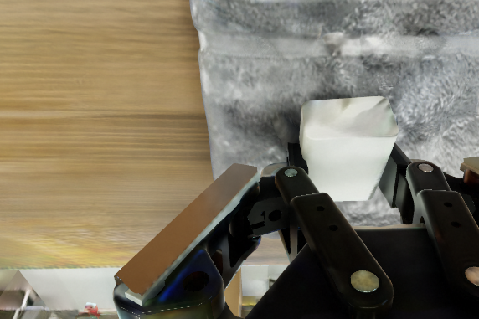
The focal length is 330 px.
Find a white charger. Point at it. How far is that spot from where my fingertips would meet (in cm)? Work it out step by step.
Where the fingertips would meet: pixel (333, 150), depth ≈ 17.1 cm
White charger: pixel (357, 146), depth ≈ 13.0 cm
Ahead = object depth − fingertip depth = 13.0 − 17.1 = -4.1 cm
Right of the fingertips ≈ 0.4 cm
Down from the fingertips ≈ -0.3 cm
Total distance = √(ahead² + right² + down²) = √((-4.1)² + 0.4² + (-0.3)²) = 4.1 cm
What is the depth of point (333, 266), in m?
0.07
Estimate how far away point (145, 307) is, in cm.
7.0
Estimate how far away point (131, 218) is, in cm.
25.3
